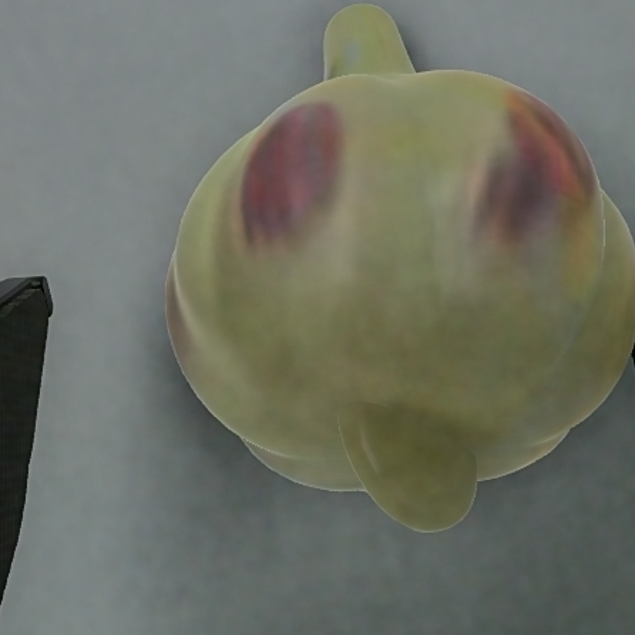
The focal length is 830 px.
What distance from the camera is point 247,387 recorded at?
9.7cm

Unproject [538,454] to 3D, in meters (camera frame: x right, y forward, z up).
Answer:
(0.029, 0.108, -0.018)

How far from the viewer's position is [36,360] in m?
0.102

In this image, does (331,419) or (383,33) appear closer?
(331,419)

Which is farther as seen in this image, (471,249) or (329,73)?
(329,73)

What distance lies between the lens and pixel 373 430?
93 mm

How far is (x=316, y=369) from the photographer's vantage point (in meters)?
0.091

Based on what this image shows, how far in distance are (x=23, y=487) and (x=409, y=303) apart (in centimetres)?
4.9

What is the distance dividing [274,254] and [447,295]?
0.019 meters

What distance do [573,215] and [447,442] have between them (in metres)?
0.032

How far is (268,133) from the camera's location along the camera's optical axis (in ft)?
0.307

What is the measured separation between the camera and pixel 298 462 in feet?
0.358

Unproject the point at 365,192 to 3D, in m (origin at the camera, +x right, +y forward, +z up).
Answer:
(0.005, 0.085, 0.013)

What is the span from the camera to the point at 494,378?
0.298ft

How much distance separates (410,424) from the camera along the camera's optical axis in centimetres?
9.7

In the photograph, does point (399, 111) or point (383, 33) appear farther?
point (383, 33)

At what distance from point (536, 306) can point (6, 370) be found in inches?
2.27
